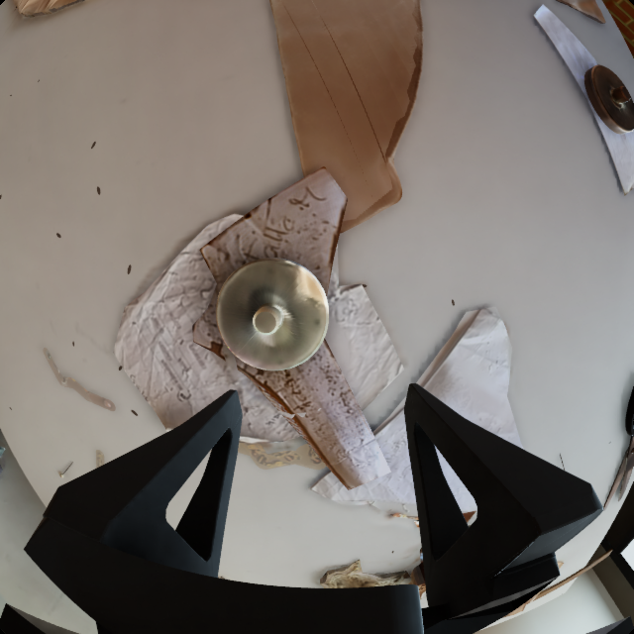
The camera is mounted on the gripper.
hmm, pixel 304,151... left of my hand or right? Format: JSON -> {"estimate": "left"}
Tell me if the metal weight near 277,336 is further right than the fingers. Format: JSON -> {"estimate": false}
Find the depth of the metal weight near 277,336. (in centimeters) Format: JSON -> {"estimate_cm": 18.1}
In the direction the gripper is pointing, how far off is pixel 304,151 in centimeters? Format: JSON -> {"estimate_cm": 11.5}
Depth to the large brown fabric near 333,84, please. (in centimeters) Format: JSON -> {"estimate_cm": 16.0}
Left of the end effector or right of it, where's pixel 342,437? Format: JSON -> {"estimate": "right"}
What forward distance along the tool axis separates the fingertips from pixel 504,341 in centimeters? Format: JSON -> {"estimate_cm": 8.1}
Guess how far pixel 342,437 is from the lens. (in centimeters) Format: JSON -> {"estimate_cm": 20.9}
